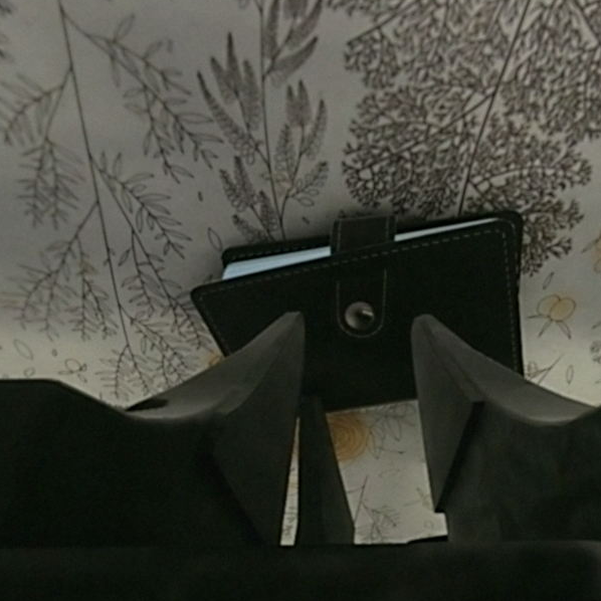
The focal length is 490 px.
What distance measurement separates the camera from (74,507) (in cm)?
4.1

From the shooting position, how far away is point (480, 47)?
0.131 metres

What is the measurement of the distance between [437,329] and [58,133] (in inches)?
5.01

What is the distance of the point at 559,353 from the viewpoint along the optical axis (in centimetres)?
19.1

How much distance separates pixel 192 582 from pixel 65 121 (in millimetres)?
159

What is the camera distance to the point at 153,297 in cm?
19.4

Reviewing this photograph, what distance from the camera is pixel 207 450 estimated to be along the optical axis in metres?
0.066

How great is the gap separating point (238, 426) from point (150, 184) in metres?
0.112

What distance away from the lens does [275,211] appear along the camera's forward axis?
0.549 feet

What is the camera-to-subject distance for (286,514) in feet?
0.903

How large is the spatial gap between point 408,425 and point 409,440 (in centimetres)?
1.1

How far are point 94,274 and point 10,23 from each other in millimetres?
80

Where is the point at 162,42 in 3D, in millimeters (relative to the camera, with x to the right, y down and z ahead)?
(-36, -70, 141)

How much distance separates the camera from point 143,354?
21.2 centimetres

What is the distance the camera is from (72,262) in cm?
18.8

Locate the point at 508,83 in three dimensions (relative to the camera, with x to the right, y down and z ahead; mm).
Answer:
(61, -62, 135)

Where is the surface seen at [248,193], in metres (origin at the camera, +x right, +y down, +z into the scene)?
(-0.015, -0.035, 0.165)
